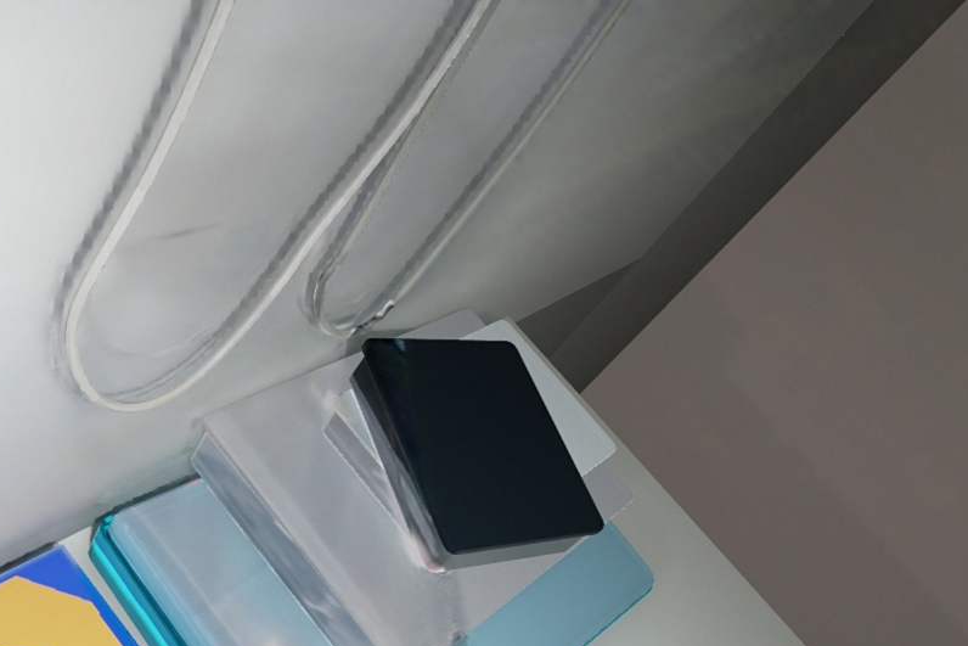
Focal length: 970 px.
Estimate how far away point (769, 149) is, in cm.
89.7
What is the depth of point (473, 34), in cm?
29.2
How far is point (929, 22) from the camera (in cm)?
95.3
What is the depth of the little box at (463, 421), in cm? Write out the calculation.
Physical size ≈ 11.1 cm
Opposite edges: (430, 339), (519, 559)
Apparent size = √((519 - 430)² + (559 - 339)²) = 237 px
Depth = focal length · physical size / apparent size = 970 · 11.1 / 237 = 45.4 cm
